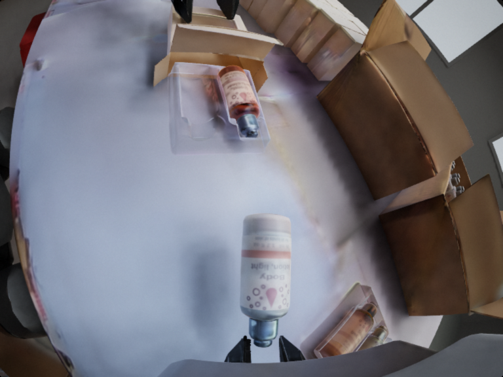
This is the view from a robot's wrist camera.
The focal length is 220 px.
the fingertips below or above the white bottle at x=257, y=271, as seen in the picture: Below
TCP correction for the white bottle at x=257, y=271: Left 0.4 centimeters, up 4.6 centimeters
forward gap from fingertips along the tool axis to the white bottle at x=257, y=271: 0.6 centimeters
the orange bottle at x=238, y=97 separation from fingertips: 18.0 centimeters
